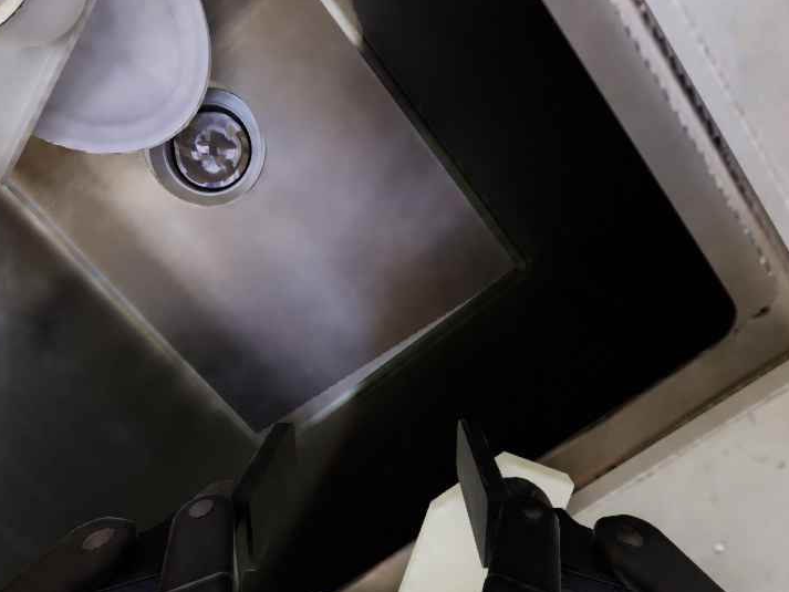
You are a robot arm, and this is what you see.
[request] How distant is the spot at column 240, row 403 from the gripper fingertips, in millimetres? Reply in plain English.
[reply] The gap between the jaw tips and the spot at column 240, row 403 is about 292 mm.
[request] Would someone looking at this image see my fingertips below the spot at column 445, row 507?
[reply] No.
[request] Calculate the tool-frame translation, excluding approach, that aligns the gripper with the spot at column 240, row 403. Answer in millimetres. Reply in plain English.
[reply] The sideways and vertical offset from the gripper's axis to the spot at column 240, row 403 is 158 mm left and 106 mm down.
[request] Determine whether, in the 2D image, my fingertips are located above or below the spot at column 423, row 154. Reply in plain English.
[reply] The fingertips appear below the spot at column 423, row 154 in the 2D image.
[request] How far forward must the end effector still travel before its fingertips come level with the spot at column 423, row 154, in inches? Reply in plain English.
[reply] Ignoring sideways offset, the spot at column 423, row 154 is ahead of the fingertips along the gripper's axis by 8.7 in.
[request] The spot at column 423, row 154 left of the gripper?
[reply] No.
